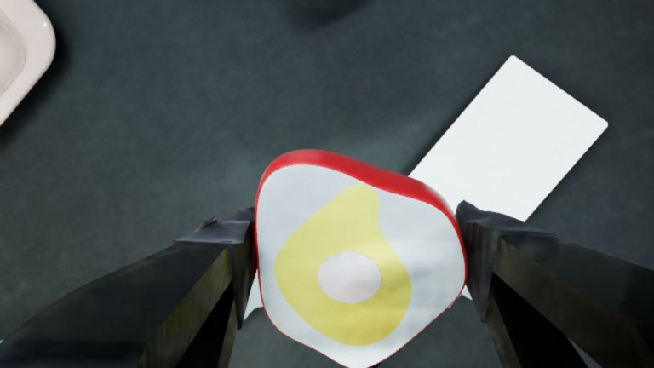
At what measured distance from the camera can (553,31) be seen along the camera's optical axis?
250 millimetres

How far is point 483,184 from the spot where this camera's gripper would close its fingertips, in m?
0.114

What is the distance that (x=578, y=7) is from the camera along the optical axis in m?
0.249

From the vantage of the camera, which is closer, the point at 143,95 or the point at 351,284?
the point at 351,284

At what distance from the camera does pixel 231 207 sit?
0.255 meters

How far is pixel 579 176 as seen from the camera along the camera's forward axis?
10.02 inches

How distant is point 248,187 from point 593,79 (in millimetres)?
164

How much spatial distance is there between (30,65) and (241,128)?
3.62 inches

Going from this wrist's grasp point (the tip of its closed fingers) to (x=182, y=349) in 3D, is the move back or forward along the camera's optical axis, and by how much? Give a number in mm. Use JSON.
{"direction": "back", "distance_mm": 60}

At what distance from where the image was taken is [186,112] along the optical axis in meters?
0.252

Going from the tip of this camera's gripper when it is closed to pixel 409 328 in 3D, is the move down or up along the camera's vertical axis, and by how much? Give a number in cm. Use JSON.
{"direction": "down", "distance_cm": 2.8}

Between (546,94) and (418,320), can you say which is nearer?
(418,320)

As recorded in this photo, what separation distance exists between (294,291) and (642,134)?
0.196 meters

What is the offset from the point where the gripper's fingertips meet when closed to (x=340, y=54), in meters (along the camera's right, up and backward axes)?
(-0.002, 0.067, -0.101)

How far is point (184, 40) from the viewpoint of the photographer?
0.817 ft

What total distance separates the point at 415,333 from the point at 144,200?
15.6cm

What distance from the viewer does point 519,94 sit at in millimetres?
247

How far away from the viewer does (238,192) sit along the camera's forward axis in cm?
25.4

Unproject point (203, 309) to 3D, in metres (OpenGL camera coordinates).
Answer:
(-0.022, -0.023, -0.101)

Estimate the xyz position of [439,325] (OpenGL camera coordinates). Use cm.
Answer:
(5.3, -6.6, -25.9)

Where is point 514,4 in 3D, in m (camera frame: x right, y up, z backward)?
(0.084, 0.080, -0.249)

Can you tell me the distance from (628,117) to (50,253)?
10.68 inches

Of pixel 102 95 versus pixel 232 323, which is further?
pixel 102 95

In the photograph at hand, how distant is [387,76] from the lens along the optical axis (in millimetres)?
251

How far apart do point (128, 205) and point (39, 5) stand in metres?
0.097
